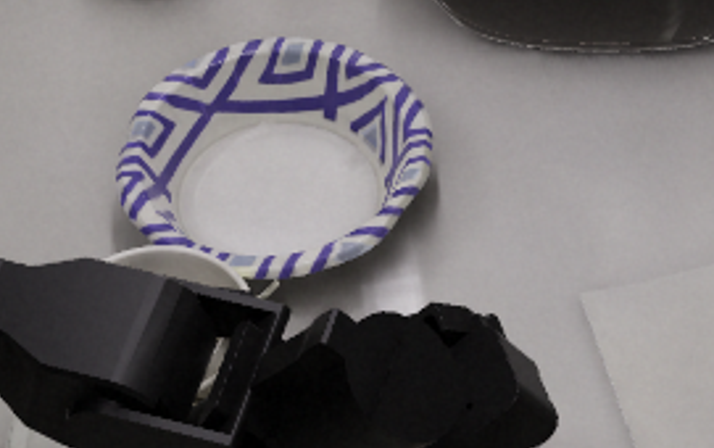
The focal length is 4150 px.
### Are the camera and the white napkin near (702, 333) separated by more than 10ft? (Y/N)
N

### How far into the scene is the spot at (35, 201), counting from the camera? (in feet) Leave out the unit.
6.7

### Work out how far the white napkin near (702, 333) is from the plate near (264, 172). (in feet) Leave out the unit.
0.8

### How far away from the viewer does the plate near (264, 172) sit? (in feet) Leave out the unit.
6.6

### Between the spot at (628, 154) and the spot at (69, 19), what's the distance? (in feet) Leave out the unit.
1.0

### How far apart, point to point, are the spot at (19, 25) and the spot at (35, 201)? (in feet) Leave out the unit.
0.4

